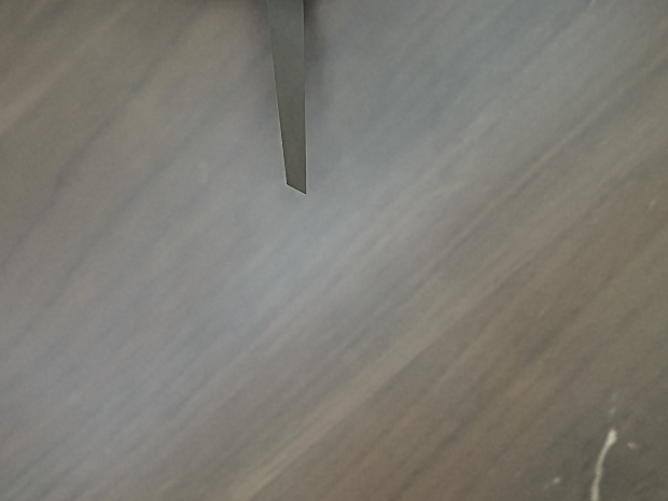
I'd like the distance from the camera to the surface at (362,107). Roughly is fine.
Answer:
25 centimetres
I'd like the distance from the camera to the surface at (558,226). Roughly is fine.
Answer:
26 centimetres
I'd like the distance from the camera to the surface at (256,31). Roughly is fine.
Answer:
25 centimetres
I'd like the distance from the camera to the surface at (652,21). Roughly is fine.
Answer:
25 centimetres
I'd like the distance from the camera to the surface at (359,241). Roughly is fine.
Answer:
26 centimetres
